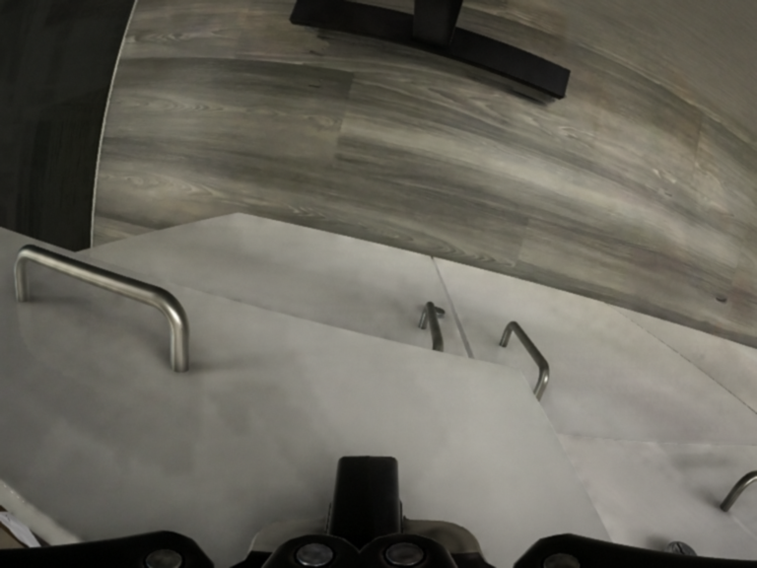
- For alignment with the surface at 146,399, what lateral step should the arm take (inches)? Number only. Positive means right.
= -2.9
- quick check: the surface at 569,512 left or right of the tool tip
= right
- What's the z-distance of the surface at 569,512 from the camera (inches)? Number only.
= 3.7
- How far do the arm's fingertips sit from the surface at 370,420 (inches)? Number only.
= 1.8
- How far forward along the gripper's axis does the surface at 146,399 sit relative to the gripper's fingertips (inches)? Number only.
= 0.8
